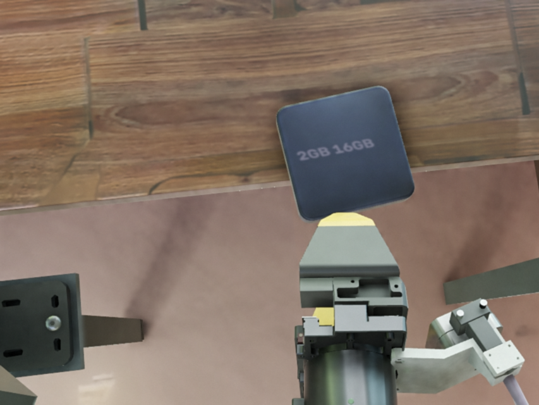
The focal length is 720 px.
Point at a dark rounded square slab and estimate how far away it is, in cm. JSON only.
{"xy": [345, 130], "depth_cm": 63.1}
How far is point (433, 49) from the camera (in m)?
0.672
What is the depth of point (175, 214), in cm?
140.1
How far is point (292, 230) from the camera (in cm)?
141.0
